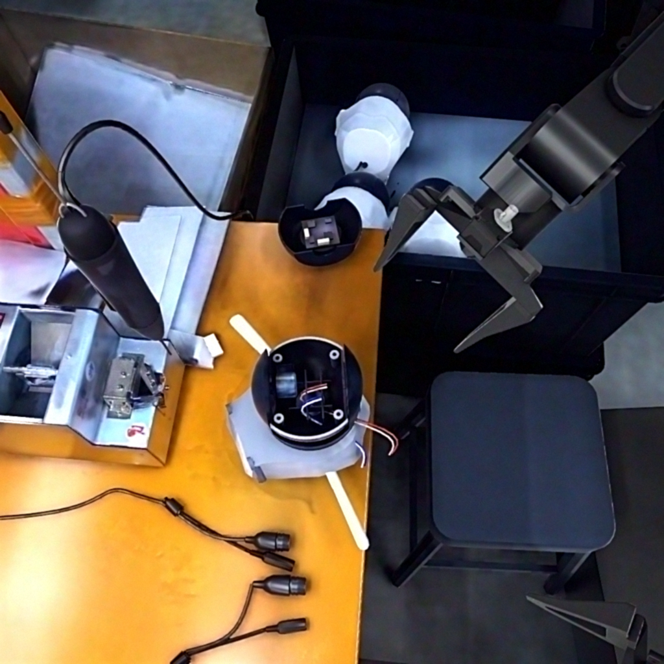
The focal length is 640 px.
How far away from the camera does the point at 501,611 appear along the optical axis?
132.4cm

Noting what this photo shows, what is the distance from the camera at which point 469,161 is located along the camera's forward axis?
1.188 m

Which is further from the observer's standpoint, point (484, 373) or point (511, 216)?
point (484, 373)

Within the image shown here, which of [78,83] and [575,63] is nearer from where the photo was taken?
[575,63]

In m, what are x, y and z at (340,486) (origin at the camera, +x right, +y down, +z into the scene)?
(0.009, 0.155, 0.642)

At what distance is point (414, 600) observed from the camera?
1337mm

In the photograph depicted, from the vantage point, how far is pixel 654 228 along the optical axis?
98.8 centimetres

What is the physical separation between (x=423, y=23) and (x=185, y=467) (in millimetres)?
932

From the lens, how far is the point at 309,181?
1178mm

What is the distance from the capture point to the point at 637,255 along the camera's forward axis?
1.037 m

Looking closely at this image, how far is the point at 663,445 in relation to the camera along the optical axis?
122.0cm

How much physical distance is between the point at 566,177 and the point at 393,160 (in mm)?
624

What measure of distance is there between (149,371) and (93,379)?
0.187 ft

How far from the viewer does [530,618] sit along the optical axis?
131.6cm

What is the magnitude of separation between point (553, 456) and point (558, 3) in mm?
1140

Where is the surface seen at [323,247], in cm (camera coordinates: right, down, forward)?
(-1.0, -10.5, 79.3)

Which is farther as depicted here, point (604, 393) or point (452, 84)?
point (604, 393)

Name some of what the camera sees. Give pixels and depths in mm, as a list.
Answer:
- black cable (258, 541): 659 mm
- stool (529, 438): 1019 mm
- black rounded cover (307, 246): 790 mm
